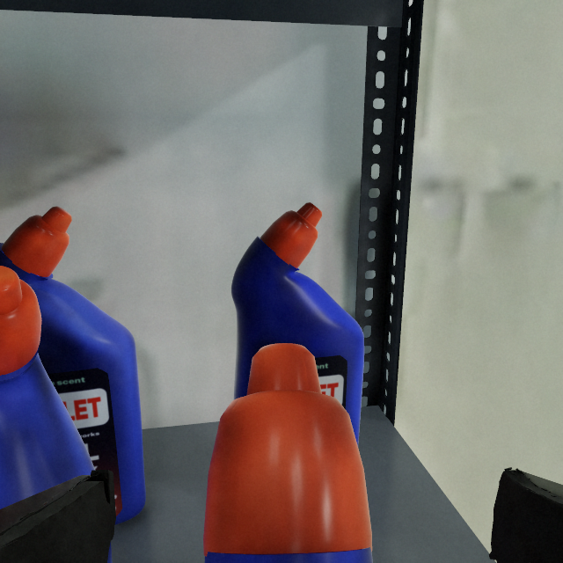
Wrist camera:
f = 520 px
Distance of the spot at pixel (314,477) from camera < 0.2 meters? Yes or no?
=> Yes
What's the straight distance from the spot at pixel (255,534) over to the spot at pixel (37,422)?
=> 0.132 meters
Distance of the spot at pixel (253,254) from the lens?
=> 0.329 meters
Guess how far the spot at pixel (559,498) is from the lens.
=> 0.063 meters
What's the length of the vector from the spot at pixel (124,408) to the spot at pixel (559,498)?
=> 0.316 meters
